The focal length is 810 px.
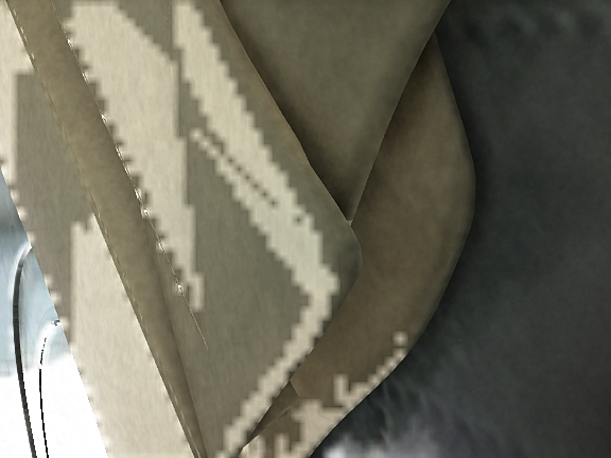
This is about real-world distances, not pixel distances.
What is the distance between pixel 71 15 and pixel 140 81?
0.033 meters

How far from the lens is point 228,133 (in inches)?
4.33

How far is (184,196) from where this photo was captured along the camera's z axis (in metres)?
0.131

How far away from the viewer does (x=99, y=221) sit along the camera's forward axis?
159 millimetres

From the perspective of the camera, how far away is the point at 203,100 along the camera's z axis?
11.8 centimetres

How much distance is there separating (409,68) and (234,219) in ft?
0.116

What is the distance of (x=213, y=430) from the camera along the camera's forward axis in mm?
130

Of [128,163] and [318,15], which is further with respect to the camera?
[128,163]

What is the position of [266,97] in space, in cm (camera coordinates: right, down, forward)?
(-0.5, -1.7, 10.4)

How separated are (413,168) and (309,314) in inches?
0.87

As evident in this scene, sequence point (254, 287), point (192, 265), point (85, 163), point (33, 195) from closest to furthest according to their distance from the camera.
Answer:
point (254, 287) < point (192, 265) < point (85, 163) < point (33, 195)

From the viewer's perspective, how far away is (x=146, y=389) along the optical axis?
14.9 cm

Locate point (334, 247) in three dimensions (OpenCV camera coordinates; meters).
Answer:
(0.003, 0.002, 0.087)

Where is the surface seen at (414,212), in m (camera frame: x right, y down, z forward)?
(0.014, -0.002, 0.101)

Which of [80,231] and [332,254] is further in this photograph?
[80,231]

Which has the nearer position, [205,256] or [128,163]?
[205,256]

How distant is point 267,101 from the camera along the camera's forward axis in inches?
4.06

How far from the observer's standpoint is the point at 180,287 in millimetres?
134

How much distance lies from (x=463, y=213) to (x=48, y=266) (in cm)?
11.9

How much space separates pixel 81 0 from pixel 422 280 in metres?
0.094

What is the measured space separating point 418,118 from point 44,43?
114 mm

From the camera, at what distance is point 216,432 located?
12.9 centimetres

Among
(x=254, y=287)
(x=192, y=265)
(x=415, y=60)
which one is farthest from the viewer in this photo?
(x=192, y=265)
